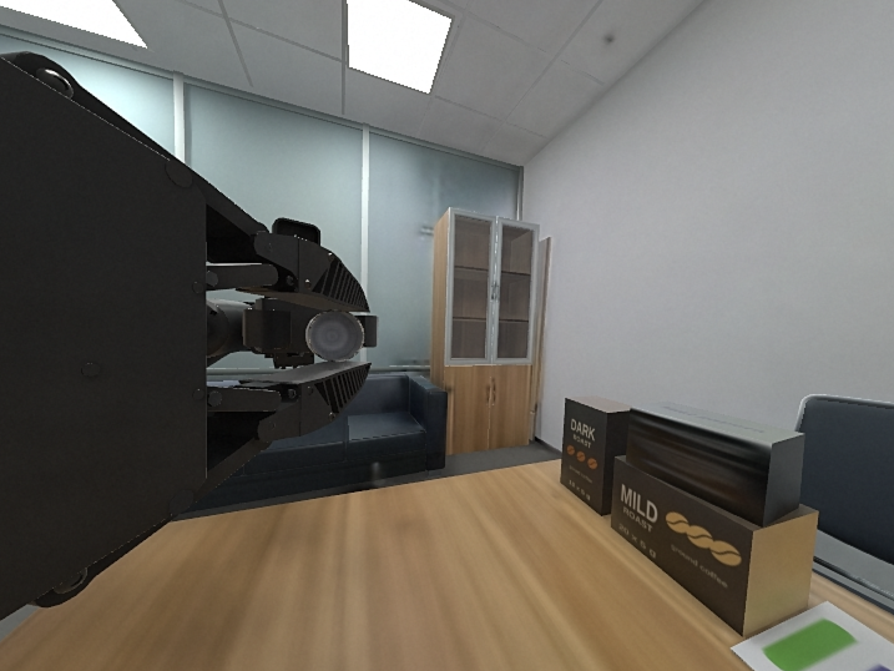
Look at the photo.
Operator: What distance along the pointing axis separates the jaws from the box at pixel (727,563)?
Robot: 0.120 meters
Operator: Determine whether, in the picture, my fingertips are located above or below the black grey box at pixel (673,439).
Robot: above
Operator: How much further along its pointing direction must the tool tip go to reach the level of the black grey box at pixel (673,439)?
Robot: 0.175 meters
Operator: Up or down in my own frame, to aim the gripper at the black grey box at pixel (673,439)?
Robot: down
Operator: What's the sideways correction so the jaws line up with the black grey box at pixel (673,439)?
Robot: right by 0.280 meters
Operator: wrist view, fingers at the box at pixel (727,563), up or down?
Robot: down
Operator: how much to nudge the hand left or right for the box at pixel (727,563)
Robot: right by 0.299 meters
